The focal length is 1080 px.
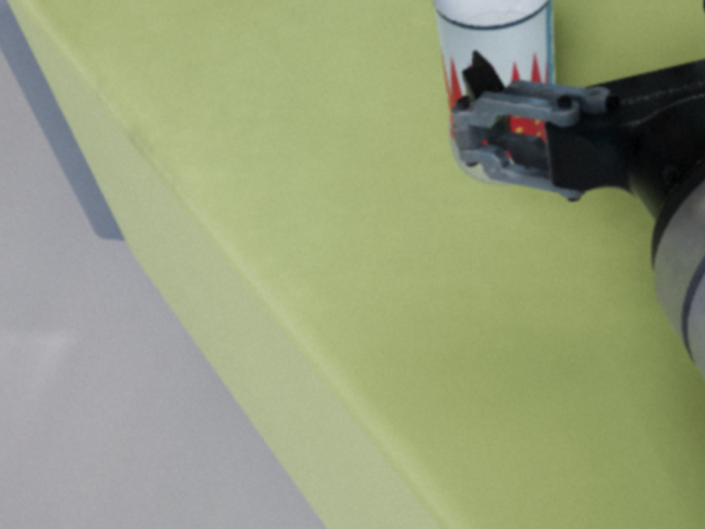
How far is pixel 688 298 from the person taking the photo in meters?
0.302

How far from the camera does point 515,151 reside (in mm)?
429

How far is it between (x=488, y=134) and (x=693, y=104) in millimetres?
91

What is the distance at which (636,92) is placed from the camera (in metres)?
0.401

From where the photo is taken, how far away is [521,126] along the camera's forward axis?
2.022 feet

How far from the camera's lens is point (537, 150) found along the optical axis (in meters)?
0.421

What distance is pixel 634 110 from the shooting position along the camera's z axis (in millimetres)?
389

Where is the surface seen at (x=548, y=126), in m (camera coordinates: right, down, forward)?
(0.071, -0.050, 0.392)

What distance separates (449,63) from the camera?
0.601 meters

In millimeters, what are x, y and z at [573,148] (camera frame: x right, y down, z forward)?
(79, -41, 388)

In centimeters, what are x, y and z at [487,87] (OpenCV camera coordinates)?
(5.4, -7.1, 43.4)

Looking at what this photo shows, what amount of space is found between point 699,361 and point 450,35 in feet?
1.051

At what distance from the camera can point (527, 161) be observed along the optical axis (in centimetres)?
42.7

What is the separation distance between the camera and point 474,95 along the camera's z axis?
0.431 metres

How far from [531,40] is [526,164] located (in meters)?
0.169
